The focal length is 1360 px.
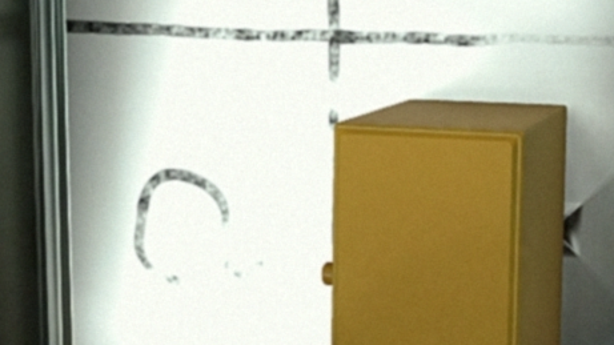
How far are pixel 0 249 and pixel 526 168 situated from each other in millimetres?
93

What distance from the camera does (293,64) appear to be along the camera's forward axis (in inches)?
8.35

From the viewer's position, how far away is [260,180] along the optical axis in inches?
8.53

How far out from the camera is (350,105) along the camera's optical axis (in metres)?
0.210

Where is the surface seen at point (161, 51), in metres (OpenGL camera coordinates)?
(-0.023, 0.020, -0.219)

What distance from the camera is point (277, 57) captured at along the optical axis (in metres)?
0.213

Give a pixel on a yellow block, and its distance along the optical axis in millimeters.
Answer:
(481, 280), 166 millimeters

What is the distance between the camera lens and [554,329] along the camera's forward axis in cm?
19.7

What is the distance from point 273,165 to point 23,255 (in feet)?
0.149

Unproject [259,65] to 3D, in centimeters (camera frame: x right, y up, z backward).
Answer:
(-0.8, 1.7, -21.4)

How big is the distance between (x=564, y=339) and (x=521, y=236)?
0.147 feet

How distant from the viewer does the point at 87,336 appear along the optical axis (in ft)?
0.755

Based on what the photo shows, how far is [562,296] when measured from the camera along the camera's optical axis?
0.203 m

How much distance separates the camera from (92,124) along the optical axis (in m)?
0.225
